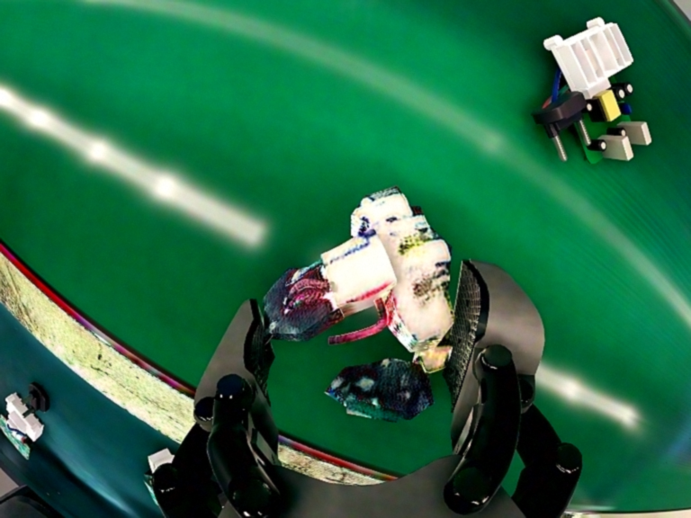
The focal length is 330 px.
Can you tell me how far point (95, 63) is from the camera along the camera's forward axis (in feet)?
0.455

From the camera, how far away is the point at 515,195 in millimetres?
149

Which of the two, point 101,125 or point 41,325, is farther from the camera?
point 41,325

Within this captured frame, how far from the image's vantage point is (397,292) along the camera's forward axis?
0.097 meters

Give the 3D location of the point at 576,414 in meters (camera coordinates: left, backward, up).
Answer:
(-0.160, -0.175, -0.107)

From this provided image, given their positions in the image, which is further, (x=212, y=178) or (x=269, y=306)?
(x=212, y=178)

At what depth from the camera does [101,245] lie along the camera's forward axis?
16.2cm

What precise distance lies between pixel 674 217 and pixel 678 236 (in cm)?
1.5

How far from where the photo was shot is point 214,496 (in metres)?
0.072

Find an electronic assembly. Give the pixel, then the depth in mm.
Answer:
[383, 230], 103 mm

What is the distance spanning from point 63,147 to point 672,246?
0.405 metres

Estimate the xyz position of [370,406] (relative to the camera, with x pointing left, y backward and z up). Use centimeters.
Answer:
(-0.9, -11.2, -5.3)

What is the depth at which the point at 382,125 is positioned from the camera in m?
0.145

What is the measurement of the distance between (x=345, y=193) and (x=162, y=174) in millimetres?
96

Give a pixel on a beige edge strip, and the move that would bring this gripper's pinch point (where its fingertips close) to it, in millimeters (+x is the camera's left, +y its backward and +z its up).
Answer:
(58,330), offset (207, -38, -37)

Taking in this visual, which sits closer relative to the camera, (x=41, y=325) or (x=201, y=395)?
(x=201, y=395)

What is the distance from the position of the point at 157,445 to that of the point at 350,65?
0.270 metres

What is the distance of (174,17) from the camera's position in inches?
5.27

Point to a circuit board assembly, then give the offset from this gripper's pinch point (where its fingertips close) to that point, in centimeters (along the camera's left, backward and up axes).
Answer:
(20, 429), offset (30.7, -4.3, -14.5)

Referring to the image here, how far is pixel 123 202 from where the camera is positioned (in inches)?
6.14
